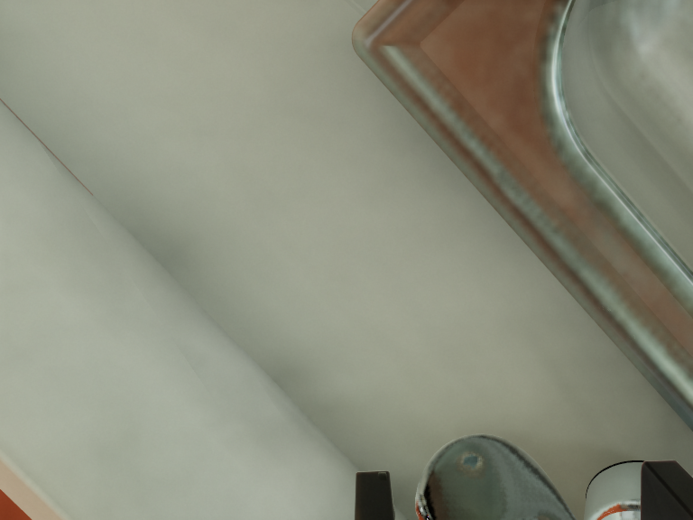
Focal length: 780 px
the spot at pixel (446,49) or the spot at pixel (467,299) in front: the spot at pixel (446,49)
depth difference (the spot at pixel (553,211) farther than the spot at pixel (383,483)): 92 millimetres
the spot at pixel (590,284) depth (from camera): 251 millimetres
